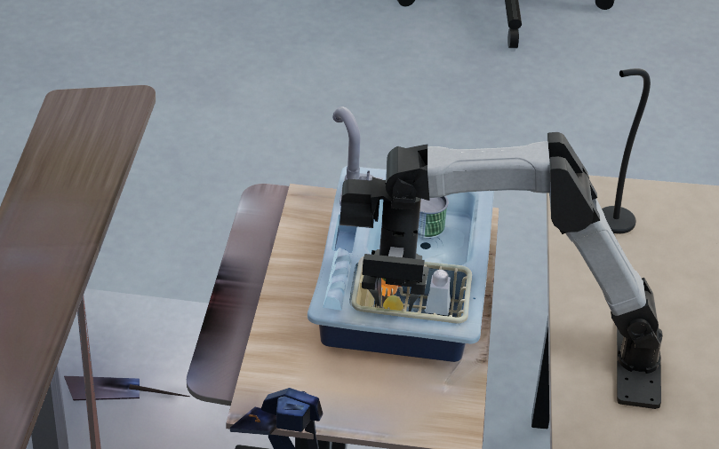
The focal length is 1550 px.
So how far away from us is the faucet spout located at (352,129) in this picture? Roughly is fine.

Maybe 8 ft.

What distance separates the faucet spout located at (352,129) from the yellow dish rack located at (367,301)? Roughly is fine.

Somewhere around 1 ft.

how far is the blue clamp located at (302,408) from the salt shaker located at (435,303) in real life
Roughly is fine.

Best guess: 1 ft.

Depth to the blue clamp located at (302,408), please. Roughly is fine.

8 ft, roughly.

